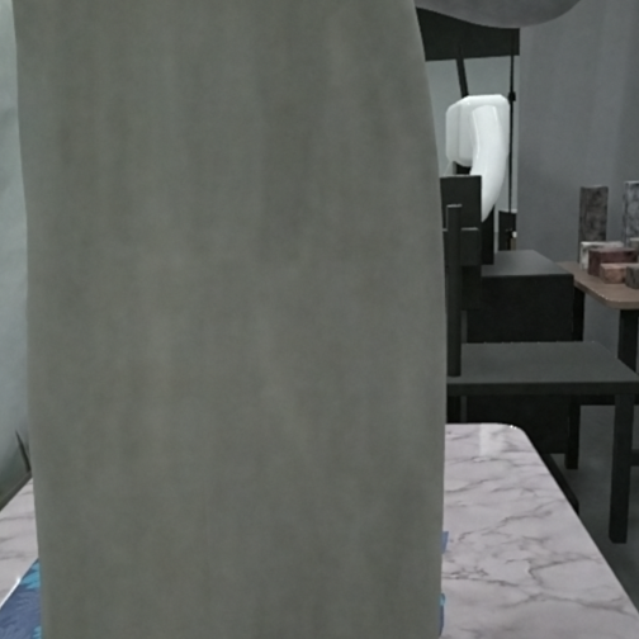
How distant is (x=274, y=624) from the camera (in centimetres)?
11.9

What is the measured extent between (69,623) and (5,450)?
1.009 m

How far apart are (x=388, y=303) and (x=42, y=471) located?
68 millimetres

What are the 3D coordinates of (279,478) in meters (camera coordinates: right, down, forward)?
(-0.006, 0.024, 0.117)

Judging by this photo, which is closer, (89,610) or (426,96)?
(89,610)

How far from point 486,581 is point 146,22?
0.772 meters

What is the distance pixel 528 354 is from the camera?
6.246 feet

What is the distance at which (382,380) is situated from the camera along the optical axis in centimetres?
13.5

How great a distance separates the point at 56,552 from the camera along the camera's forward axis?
0.136m

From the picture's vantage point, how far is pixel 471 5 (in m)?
0.547

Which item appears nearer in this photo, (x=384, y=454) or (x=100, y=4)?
(x=100, y=4)

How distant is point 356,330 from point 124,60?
0.055 meters

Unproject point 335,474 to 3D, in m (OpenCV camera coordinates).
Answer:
(0.002, 0.024, 0.124)

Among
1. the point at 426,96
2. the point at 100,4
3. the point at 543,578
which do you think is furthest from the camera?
the point at 543,578

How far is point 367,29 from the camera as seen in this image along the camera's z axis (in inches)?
4.76

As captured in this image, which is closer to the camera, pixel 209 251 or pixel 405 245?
pixel 209 251

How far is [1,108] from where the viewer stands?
40.84 inches

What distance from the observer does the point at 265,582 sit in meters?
0.118

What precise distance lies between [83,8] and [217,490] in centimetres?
7.1

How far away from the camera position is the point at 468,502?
96.3cm

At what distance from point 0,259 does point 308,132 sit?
3.380 feet

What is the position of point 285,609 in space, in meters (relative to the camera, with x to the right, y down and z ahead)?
(-0.005, 0.045, 0.120)

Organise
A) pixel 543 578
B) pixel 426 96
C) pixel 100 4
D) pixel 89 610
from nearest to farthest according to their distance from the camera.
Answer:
1. pixel 100 4
2. pixel 89 610
3. pixel 426 96
4. pixel 543 578
